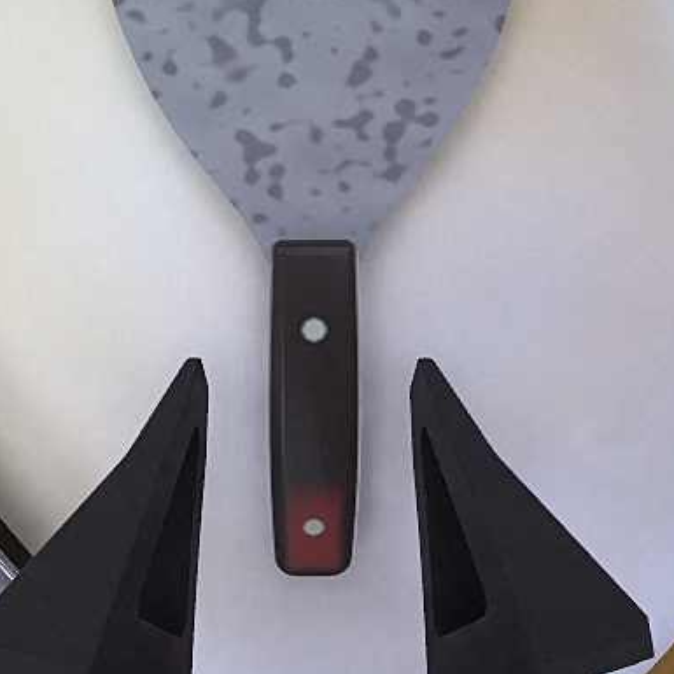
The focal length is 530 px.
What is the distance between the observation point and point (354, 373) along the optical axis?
0.453ft

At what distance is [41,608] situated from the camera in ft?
0.194

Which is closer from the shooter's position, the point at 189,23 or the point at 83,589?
the point at 83,589

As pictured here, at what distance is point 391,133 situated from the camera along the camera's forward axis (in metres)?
0.128

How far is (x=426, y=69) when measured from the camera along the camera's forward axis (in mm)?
124

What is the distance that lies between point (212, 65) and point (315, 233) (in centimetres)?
5.2

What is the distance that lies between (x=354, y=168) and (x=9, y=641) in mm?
123

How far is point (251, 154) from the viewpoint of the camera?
0.419 ft

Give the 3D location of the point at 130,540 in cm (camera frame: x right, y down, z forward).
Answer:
(-3.0, 3.1, 7.2)

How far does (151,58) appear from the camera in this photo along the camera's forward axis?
0.119m

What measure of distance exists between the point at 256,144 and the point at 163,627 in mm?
117

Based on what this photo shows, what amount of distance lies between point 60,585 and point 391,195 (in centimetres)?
11.3

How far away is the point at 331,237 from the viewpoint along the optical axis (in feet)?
0.441

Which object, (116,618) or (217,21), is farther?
(217,21)

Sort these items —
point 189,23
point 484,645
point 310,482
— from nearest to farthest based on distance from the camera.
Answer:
point 484,645, point 189,23, point 310,482

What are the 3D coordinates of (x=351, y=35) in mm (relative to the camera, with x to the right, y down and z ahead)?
(4, -76, 120)

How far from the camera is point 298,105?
0.410ft
